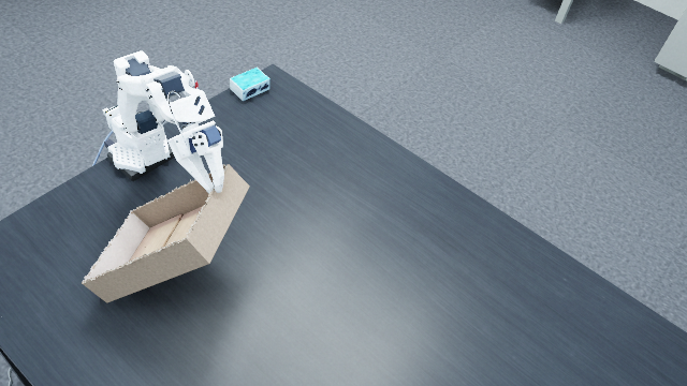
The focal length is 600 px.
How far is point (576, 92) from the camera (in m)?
2.17
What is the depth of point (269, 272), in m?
1.02
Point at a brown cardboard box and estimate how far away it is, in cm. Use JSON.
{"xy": [159, 242], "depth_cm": 95.6}
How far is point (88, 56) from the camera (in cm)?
203.7
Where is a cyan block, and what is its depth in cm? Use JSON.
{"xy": [252, 77], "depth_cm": 130.1}
